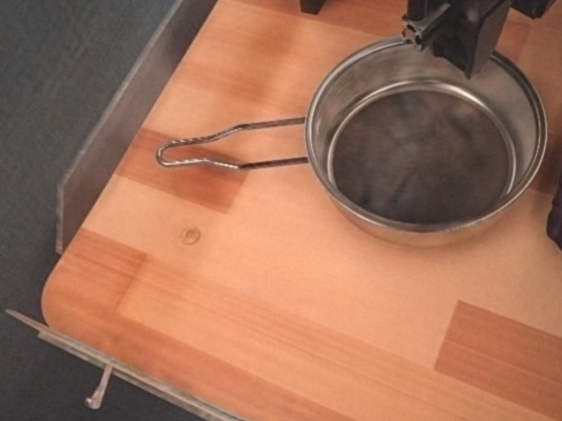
**Question:** Which sits closer to the camera, the spot at [428, 375] or the silver pot at [447, 156], in this frame?
**Answer:** spot at [428, 375]

**Question:** Which is nearer to us in this shot, the spot at [314, 169] or the spot at [233, 42]?
**Answer:** spot at [314, 169]

**Question:** What's the camera depth reading for the spot at [145, 158], in centimeters? Just the number.
**Answer:** 30.6

**Question:** please estimate depth for the spot at [116, 222]
Report lengths in centimeters. Just the number.
**Answer:** 29.2

**Question:** What's the camera depth reading for the spot at [392, 30], in centimeters? Just the number.
**Answer:** 31.9

**Question:** I'm checking: the spot at [291, 106] further than 70 centimeters from the camera? (yes/no)
**Answer:** No

